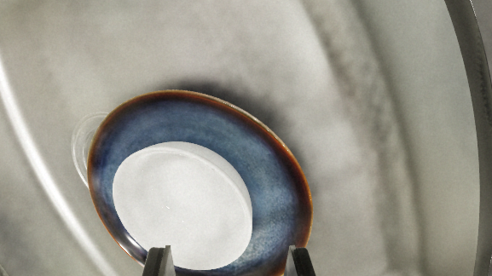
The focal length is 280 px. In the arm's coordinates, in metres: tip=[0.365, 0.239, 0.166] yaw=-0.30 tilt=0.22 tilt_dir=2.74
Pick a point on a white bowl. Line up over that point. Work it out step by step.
White bowl: at (163, 212)
Spot straight below the gripper: (261, 149)
Error right in the image ≈ -0.091 m
Error up in the image ≈ -0.076 m
Image right, in the arm's axes = (cos(yaw), sin(yaw)) = (cos(-0.30), sin(-0.30)) = (0.955, -0.296)
Image up, in the arm's axes = (-sin(yaw), cos(yaw)) = (0.296, 0.955)
Move = error right × image right + error up × image up = -0.091 × (0.955, -0.296) + (-0.076) × (0.296, 0.955) = (-0.109, -0.046) m
New position = tip + move = (0.365, 0.239) + (-0.109, -0.046) = (0.256, 0.193) m
Distance to move = √((-0.109)² + (-0.046)²) = 0.118 m
Lined up already (within 0.02 m)? 0.118 ≥ 0.02, so no
